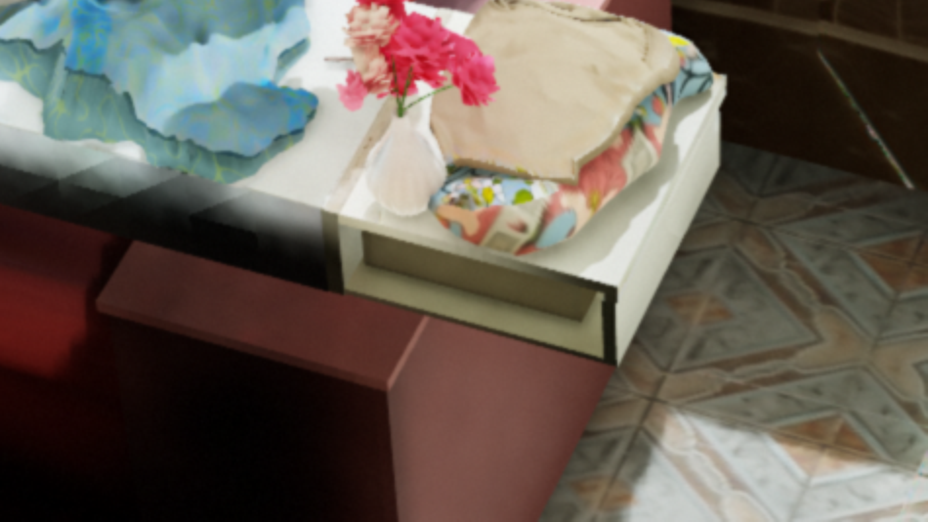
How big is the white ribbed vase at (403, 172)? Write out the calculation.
True span: about 8.4 cm
Edges: (386, 207), (423, 135)
Span in pixels = sqrt((423 - 386)^2 + (207 - 135)^2) = 81 px
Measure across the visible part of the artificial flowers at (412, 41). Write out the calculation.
True span: about 13.5 cm
Edges: (345, 34), (478, 48)
Span in pixels = sqrt((478 - 345)^2 + (48 - 34)^2) = 134 px
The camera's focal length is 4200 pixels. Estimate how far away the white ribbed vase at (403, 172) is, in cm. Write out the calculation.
Distance from the camera = focal length * true span / span in pixels = 4200 * 8.4 / 81 = 435.6 cm
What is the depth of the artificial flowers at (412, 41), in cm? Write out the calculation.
Distance from the camera = focal length * true span / span in pixels = 4200 * 13.5 / 134 = 423.1 cm
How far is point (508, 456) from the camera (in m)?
5.035
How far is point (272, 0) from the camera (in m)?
4.568
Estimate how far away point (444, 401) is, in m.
4.743
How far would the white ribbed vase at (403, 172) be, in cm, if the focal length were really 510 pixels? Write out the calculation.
Distance from the camera = focal length * true span / span in pixels = 510 * 8.4 / 81 = 52.9 cm
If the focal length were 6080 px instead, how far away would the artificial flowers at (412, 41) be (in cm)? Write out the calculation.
Distance from the camera = focal length * true span / span in pixels = 6080 * 13.5 / 134 = 612.5 cm
